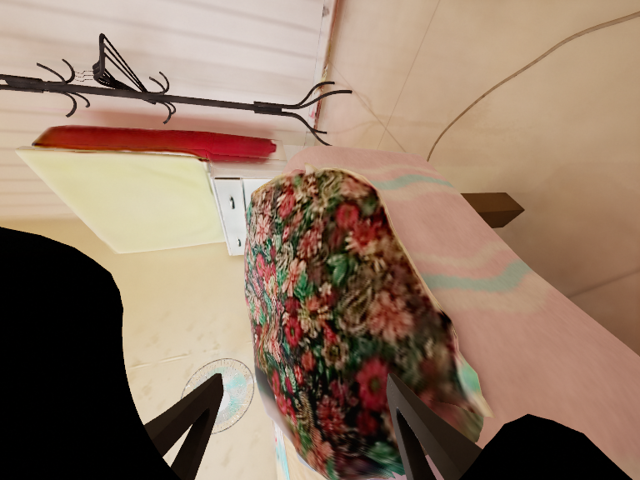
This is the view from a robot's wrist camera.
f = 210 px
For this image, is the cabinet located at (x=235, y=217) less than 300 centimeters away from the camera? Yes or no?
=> Yes.
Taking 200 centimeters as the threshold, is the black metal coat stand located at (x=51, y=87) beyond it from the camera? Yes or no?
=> No.
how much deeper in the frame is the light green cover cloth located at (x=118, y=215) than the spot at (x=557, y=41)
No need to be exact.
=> Measured from the camera, the light green cover cloth located at (x=118, y=215) sits behind the spot at (x=557, y=41) by 96 centimeters.
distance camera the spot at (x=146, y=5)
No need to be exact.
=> The distance from the camera to the spot at (x=146, y=5) comes out to 110 centimeters.
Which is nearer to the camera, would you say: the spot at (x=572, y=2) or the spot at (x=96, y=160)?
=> The nearer to the camera, of the spot at (x=572, y=2) and the spot at (x=96, y=160), is the spot at (x=572, y=2).
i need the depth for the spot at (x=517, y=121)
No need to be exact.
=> The spot at (x=517, y=121) appears at a camera distance of 48 centimeters.
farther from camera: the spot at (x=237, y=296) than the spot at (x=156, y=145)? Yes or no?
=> Yes.
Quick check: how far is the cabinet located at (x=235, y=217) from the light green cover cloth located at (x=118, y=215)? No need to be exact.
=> The cabinet located at (x=235, y=217) and the light green cover cloth located at (x=118, y=215) are 71 centimeters apart.
